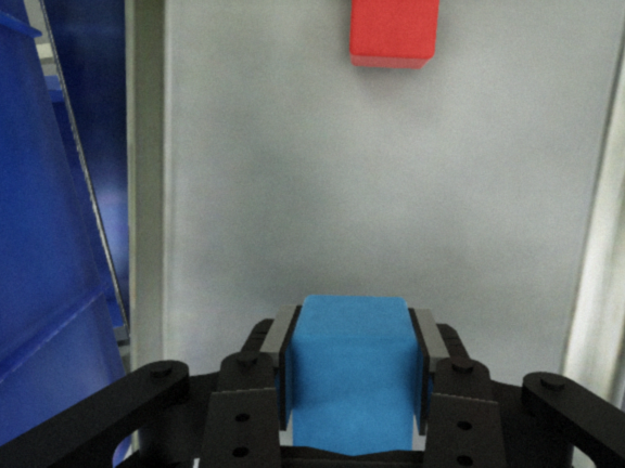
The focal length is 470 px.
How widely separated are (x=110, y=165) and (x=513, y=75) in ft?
0.699

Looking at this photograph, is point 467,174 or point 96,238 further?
point 96,238

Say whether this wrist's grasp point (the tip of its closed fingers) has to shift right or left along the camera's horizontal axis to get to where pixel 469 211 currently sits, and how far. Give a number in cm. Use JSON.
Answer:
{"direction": "right", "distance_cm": 6.9}

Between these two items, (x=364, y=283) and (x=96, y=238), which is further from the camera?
(x=96, y=238)

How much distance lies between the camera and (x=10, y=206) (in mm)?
209

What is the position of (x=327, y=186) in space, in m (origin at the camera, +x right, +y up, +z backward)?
(0.008, 0.025, -0.247)

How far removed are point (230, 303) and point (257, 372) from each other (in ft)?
0.532

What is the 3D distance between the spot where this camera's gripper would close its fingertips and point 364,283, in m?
0.108

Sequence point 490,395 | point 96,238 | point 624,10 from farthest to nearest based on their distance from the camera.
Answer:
1. point 96,238
2. point 624,10
3. point 490,395

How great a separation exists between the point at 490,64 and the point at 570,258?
109mm

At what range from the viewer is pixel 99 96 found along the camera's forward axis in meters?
0.252

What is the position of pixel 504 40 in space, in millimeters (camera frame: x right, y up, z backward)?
(93, 94, -223)

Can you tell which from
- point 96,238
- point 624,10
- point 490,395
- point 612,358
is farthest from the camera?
point 96,238

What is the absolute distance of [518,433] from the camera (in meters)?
0.098

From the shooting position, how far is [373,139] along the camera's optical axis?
23.9 cm

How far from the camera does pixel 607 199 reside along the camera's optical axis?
234 millimetres

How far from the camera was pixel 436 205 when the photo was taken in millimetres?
243

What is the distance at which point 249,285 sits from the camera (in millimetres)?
262

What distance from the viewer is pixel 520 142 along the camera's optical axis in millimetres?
232

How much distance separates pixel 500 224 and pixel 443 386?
0.535ft

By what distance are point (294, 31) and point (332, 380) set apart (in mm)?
174

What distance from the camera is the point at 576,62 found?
22.2cm

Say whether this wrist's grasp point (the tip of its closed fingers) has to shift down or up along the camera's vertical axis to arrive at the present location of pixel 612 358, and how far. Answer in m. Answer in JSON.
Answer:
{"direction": "down", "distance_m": 0.031}

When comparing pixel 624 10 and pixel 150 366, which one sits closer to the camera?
pixel 150 366

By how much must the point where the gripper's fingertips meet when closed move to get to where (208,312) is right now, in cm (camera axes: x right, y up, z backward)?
(-7.1, -1.0, -11.9)

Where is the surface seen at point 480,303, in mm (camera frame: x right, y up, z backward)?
(91, -38, -252)
